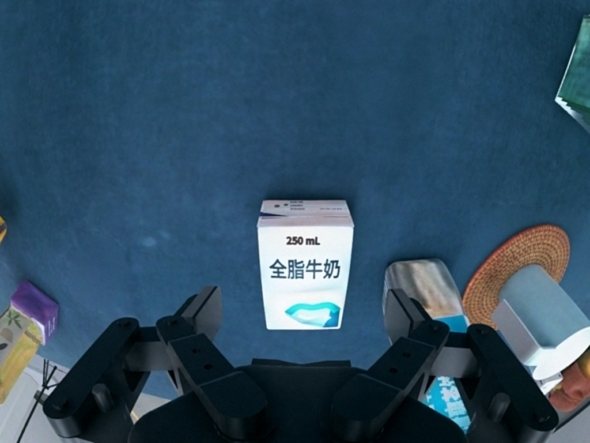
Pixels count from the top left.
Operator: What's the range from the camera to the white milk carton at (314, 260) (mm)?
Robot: 206 millimeters.
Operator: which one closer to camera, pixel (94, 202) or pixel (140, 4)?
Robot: Pixel (140, 4).
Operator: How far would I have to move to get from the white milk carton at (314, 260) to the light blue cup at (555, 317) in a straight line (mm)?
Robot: 231 millimeters.
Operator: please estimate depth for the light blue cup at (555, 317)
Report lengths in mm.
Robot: 190 millimeters.
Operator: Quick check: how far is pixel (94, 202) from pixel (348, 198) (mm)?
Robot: 228 millimeters.
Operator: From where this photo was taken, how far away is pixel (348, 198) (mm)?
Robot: 228 millimeters.
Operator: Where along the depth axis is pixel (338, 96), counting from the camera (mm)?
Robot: 189 millimeters.
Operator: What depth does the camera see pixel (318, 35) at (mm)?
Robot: 168 millimeters.
